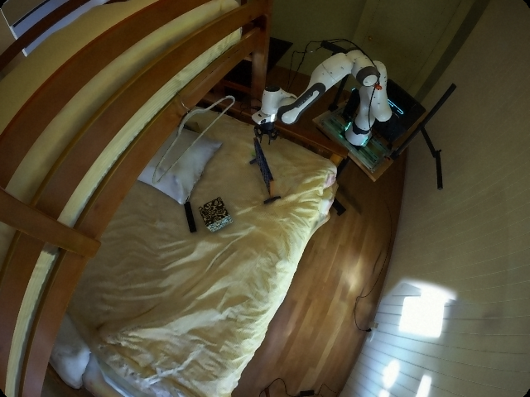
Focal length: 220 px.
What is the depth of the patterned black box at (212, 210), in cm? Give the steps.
True size ~ 14.5 cm
Edges: (208, 201), (221, 227)
Size in pixels = sqrt((221 - 208)**2 + (227 - 201)**2) = 29 px
Depth = focal length * true size / size in pixels = 220 * 14.5 / 29 = 110.0 cm
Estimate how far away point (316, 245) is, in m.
1.954
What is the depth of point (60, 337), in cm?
70.5
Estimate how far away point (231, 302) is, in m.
0.994
